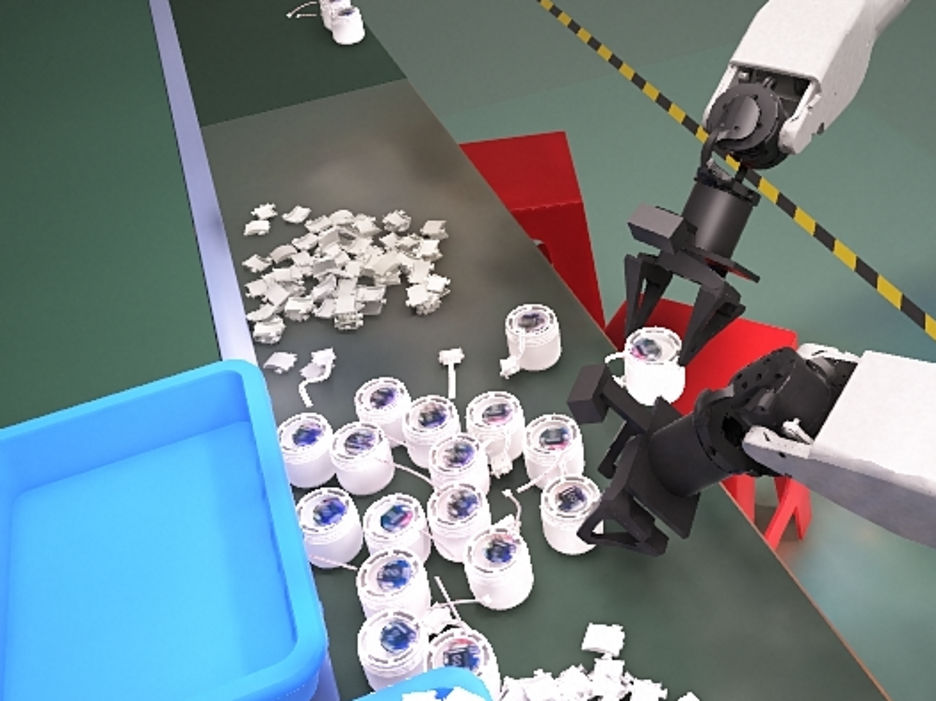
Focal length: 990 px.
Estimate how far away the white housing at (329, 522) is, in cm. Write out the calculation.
Real span ≈ 6.9 cm
Endpoints: (322, 489), (340, 565)
Span in the image = √((340 − 322)² + (565 − 489)²) = 78 px
Distance from the camera = focal length × real span / span in the image = 990 × 6.9 / 78 = 87.6 cm
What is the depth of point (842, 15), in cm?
88.3
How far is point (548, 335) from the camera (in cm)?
103.3
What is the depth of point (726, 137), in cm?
85.7
